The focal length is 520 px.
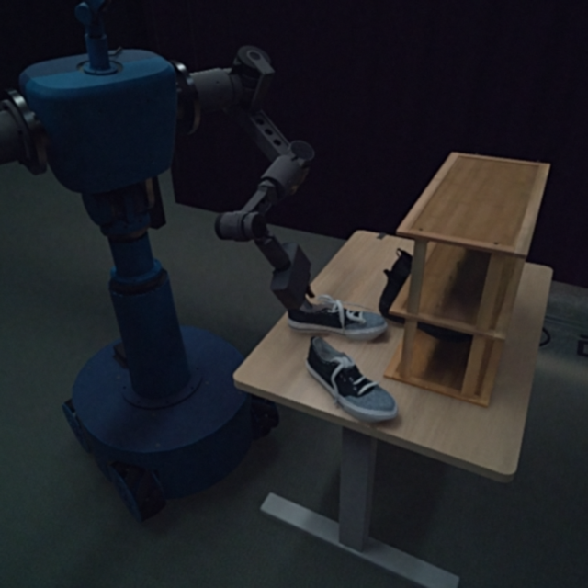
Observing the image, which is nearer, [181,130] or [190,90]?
[190,90]

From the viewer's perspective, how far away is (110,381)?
162.5 cm

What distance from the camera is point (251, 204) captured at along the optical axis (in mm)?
1146

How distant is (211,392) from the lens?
1571 mm

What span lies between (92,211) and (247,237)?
41.4cm

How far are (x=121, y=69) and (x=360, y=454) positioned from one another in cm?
98.8

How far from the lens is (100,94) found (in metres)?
1.008

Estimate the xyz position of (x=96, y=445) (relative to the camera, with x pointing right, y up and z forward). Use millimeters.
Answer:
(-567, -433, 1484)

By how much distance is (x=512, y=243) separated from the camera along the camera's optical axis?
0.915 metres

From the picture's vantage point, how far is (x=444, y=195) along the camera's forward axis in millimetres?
1092

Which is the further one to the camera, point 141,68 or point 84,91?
point 141,68

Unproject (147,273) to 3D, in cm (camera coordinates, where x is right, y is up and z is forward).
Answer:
(-38.6, 5.4, 136.4)

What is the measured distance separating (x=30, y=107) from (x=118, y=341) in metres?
0.945

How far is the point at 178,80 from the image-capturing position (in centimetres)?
118.4

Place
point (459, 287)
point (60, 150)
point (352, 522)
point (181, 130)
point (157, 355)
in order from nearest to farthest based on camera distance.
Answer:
point (60, 150)
point (459, 287)
point (181, 130)
point (352, 522)
point (157, 355)

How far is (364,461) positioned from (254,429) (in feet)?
1.872

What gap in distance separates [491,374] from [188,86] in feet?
3.074

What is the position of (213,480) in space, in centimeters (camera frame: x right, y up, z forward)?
(-23.9, -55.6, 154.2)

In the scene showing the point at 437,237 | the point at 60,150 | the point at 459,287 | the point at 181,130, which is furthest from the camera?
the point at 181,130

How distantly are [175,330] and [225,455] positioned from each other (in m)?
0.400

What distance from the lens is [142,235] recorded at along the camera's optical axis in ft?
4.502

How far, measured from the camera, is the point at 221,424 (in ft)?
4.815

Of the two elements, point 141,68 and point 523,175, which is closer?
point 141,68
